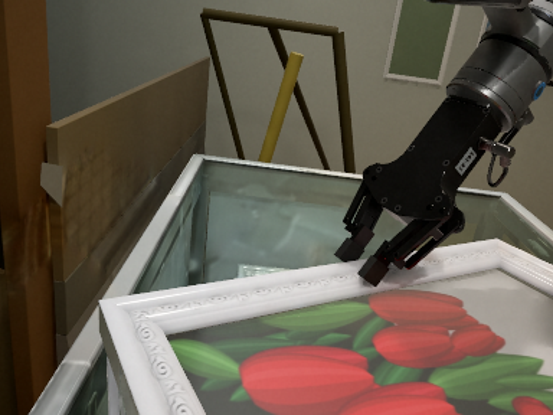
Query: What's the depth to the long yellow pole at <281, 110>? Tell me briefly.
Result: Around 1.59 m.
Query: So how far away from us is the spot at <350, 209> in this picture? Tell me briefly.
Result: 0.38 m or so.
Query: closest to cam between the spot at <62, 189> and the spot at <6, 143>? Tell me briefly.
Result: It looks like the spot at <6, 143> is nearer.
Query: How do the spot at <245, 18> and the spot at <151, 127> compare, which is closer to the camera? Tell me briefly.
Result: That would be the spot at <245, 18>.
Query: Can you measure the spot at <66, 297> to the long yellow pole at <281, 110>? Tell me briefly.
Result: My estimate is 0.85 m.
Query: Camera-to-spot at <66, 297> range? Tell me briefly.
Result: I'd estimate 1.39 m.
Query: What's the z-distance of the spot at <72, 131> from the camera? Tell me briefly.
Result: I'd say 1.29 m.
